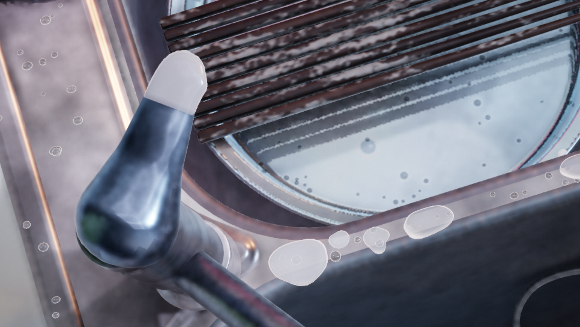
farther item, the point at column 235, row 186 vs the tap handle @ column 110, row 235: The point at column 235, row 186.
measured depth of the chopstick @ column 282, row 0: 1.36 meters.
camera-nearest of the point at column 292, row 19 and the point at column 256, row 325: The point at column 256, row 325.
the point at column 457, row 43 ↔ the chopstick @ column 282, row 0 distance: 0.11 meters.
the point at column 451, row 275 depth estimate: 1.29 meters.
